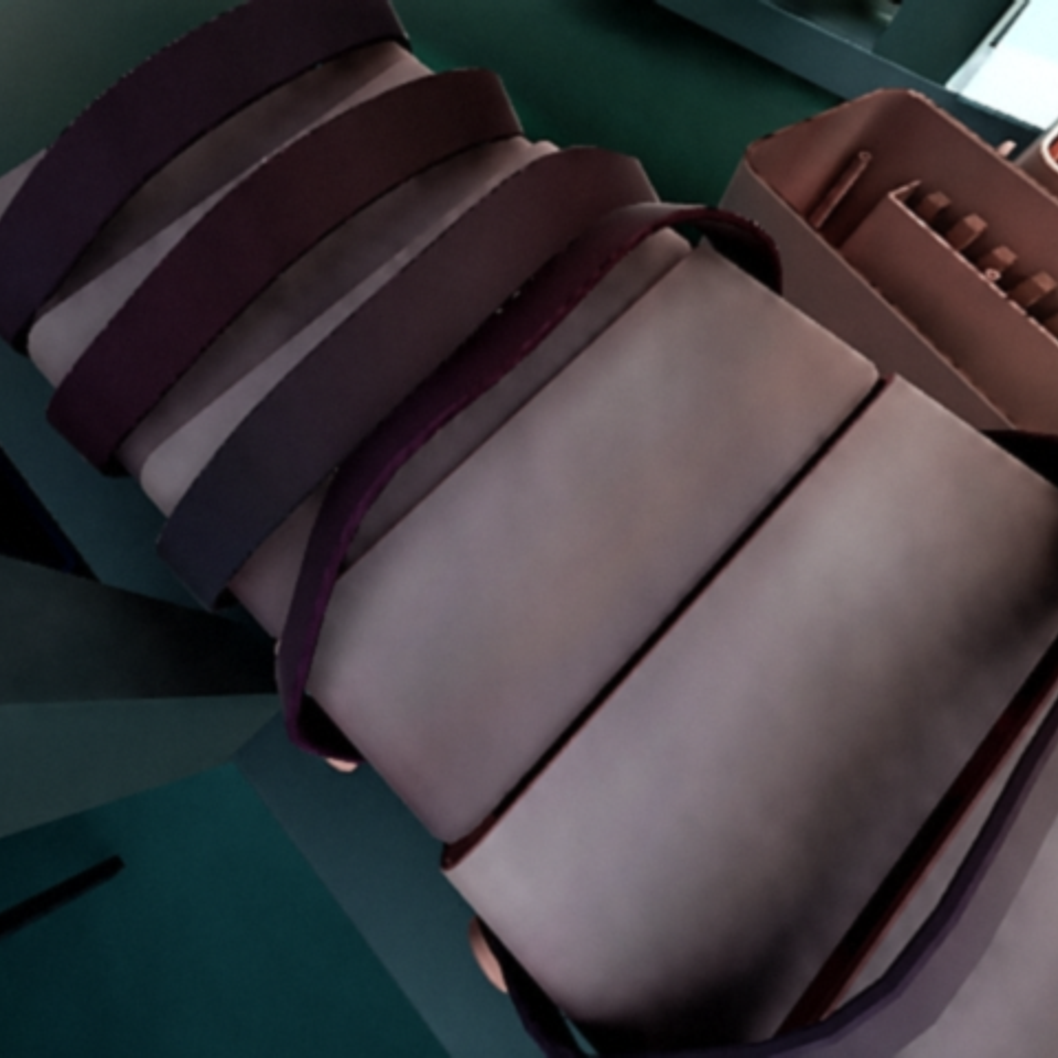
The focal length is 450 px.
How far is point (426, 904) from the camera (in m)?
0.158
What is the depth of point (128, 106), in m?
0.122
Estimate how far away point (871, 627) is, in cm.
9.7
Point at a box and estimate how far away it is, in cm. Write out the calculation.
Position in the image: (320, 245)
Edge pixels: (55, 431), (475, 68)
Size in the image = sqrt((475 - 55)^2 + (431 - 68)^2) = 555 px
Real size: about 15.4 cm
Distance = focal length * real size / size in the image = 450 * 15.4 / 555 = 12.5 cm
